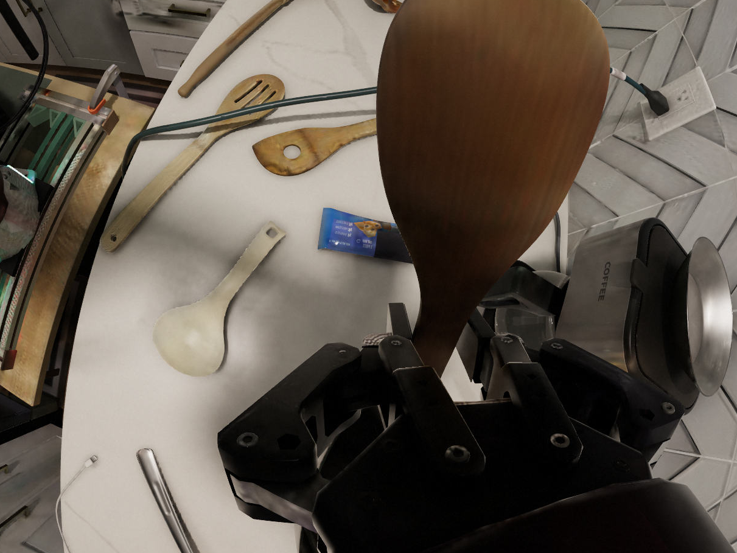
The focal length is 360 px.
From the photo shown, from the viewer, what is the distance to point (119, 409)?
1.025 ft

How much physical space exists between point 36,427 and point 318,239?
124.6 cm

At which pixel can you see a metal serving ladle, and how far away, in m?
(147, 465), 0.306 m

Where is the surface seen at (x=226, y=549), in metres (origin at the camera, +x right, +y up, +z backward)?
(-0.168, -0.325, -0.318)

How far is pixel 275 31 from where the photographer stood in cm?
43.1

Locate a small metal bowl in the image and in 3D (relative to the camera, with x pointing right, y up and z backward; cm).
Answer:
(705, 310), at (32.3, -3.2, -23.6)

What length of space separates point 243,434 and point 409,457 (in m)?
0.039

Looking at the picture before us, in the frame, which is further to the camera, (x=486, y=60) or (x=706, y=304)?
(x=706, y=304)

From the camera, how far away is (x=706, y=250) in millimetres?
218

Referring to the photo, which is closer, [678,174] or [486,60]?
[486,60]

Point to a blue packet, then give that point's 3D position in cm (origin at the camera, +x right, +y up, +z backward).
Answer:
(372, 239), at (0.4, 4.2, -41.1)

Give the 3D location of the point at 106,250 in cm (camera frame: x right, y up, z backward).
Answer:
(-29.3, 3.0, -32.7)

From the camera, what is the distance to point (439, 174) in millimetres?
92

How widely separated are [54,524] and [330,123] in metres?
0.948

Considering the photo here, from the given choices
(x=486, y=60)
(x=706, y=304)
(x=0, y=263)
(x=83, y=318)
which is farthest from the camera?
(x=0, y=263)

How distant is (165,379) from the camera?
334 millimetres

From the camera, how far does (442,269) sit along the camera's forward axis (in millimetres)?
116

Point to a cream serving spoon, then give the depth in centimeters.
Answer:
[187, 333], 34.6 centimeters

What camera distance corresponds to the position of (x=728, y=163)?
0.814 feet

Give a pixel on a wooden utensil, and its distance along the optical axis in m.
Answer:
(455,75), 0.071 m

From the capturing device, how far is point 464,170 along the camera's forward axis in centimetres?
9.0

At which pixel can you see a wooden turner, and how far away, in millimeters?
(311, 149), 410 millimeters

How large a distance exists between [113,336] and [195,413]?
0.126 m
